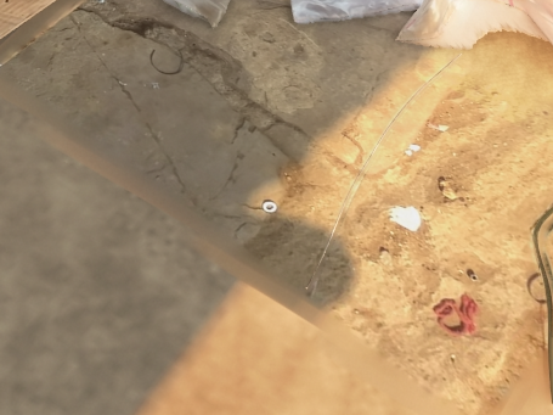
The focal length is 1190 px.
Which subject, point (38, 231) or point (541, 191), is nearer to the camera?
point (38, 231)

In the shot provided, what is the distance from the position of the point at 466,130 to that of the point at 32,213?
0.637 metres

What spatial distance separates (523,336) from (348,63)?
0.497m

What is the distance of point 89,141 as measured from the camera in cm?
165.9

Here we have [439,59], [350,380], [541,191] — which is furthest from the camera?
[439,59]

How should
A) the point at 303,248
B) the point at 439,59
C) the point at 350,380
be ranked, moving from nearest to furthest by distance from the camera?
1. the point at 350,380
2. the point at 303,248
3. the point at 439,59

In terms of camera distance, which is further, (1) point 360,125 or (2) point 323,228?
(1) point 360,125

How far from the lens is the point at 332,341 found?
1.522 meters

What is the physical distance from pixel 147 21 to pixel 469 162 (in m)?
0.527

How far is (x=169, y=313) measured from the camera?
1.515 metres

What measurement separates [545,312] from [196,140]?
21.01 inches

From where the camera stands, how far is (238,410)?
57.11 inches

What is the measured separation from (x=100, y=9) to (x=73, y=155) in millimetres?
283

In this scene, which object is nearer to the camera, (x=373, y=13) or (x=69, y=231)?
(x=69, y=231)

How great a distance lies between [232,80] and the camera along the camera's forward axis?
1.750m

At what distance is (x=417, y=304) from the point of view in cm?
157.1

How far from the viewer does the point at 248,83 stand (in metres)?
1.750

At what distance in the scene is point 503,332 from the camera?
1565mm

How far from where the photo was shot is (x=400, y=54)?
181.9 centimetres

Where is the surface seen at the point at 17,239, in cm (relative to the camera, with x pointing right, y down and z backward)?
(-33.8, 4.1, -155.4)

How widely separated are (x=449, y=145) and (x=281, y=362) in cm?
44.1

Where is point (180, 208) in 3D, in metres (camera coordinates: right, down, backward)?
(-0.130, 0.002, -1.608)

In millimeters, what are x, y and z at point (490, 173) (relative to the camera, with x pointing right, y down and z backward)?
(307, -49, -1711)
